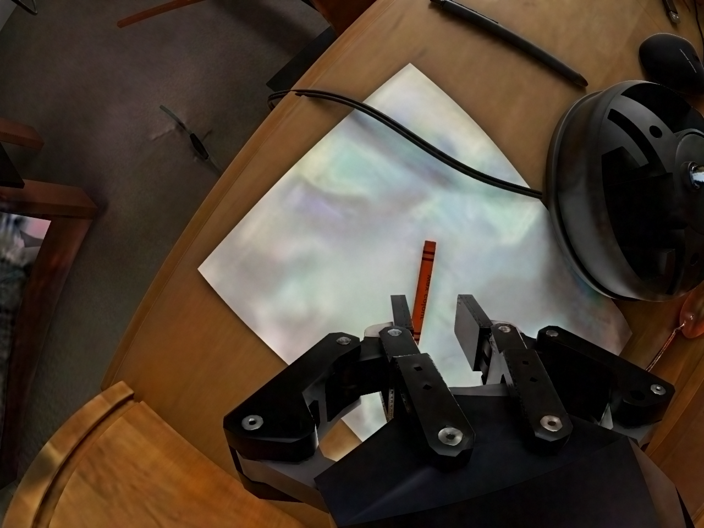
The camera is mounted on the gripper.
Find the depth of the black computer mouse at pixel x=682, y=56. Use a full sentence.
The camera is separated from the black computer mouse at pixel x=682, y=56 by 17.6 cm.
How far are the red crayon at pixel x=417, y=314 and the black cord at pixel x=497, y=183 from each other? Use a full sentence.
distance from the red crayon at pixel x=417, y=314 to the black cord at pixel x=497, y=183 is roughly 10.4 cm
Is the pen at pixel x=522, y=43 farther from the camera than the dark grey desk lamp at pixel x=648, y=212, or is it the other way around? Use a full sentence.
Comparing how far the pen at pixel x=522, y=43 and the dark grey desk lamp at pixel x=648, y=212 are from the camera, the farther is the pen.
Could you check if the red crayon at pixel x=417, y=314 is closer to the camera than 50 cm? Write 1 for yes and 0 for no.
1
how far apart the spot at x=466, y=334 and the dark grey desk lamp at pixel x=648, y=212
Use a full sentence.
The vector from the spot at x=466, y=334 to the dark grey desk lamp at pixel x=648, y=212 has a length of 16.0 cm.
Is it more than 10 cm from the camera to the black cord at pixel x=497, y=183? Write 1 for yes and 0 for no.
1
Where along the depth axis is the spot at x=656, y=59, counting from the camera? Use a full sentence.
Measured from the camera, the spot at x=656, y=59 is 19.0 cm away.
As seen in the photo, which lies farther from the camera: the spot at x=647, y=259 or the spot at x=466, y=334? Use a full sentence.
Of the spot at x=647, y=259 and the spot at x=466, y=334, the one farther from the camera is the spot at x=647, y=259.
